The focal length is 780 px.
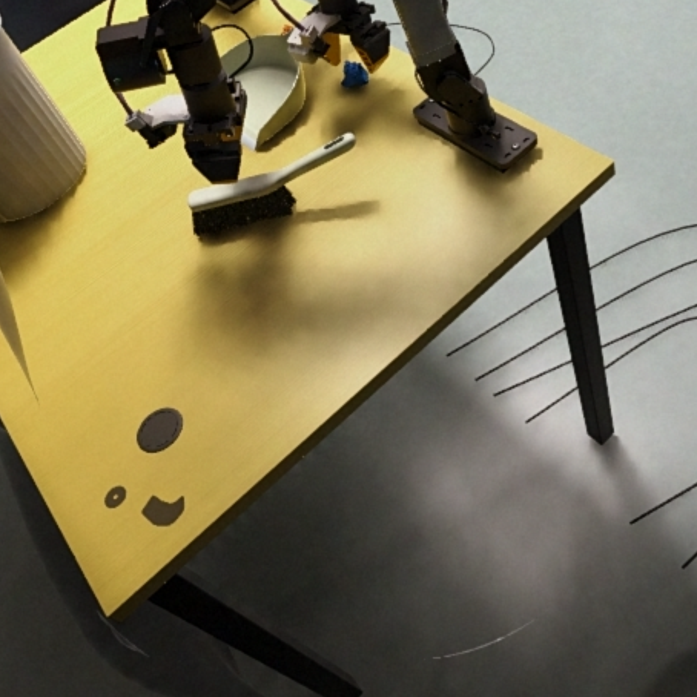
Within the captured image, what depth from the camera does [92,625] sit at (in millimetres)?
1123

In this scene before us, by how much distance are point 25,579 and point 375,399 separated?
0.846 meters

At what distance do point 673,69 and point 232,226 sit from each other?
5.022 ft

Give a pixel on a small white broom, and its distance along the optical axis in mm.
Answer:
(221, 206), 1101 mm

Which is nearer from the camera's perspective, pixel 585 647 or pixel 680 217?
pixel 585 647

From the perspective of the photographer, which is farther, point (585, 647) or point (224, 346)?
point (585, 647)

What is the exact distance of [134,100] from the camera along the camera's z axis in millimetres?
1404

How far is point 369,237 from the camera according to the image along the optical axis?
1.034m

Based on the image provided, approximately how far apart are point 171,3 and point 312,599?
3.788 feet

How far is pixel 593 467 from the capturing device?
1529 mm

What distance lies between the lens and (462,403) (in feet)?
5.598

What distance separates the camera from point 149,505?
3.020 feet

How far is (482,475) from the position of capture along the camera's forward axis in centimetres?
160.2

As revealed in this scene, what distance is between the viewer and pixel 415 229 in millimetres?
1015

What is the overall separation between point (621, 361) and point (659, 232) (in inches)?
14.46

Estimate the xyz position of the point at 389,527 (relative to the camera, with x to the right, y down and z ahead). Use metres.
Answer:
(0.086, 0.355, 1.615)

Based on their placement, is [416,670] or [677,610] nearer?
[677,610]

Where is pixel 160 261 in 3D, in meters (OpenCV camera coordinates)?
(-0.264, -0.127, 1.142)
